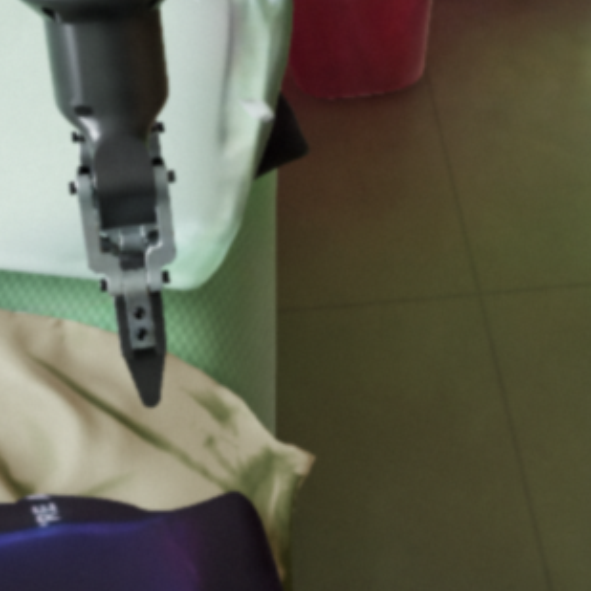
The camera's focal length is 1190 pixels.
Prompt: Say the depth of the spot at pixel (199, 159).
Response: 690 millimetres.

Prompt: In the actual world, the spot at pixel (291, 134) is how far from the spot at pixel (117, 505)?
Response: It comes to 263 millimetres.

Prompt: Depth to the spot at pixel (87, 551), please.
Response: Approximately 556 millimetres.

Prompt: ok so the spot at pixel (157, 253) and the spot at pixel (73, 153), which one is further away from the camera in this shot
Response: The farther one is the spot at pixel (73, 153).

